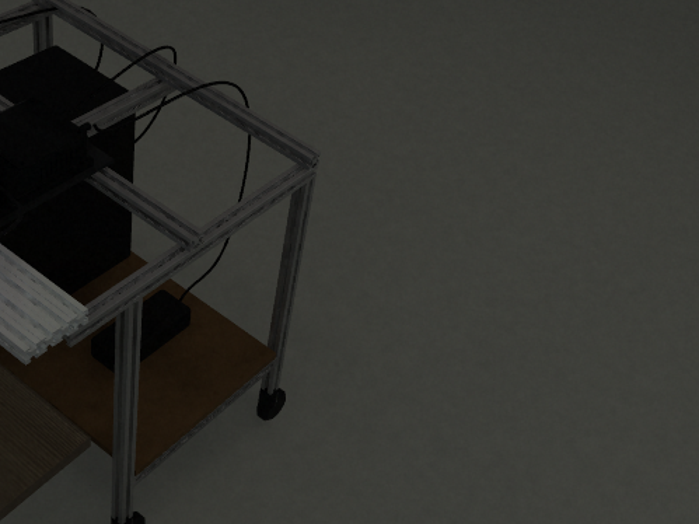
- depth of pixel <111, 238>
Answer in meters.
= 1.57
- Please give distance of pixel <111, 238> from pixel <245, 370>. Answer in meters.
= 0.28
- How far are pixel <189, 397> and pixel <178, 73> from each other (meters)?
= 0.43
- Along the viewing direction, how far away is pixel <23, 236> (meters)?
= 1.40
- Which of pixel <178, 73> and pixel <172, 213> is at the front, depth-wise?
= pixel <172, 213>
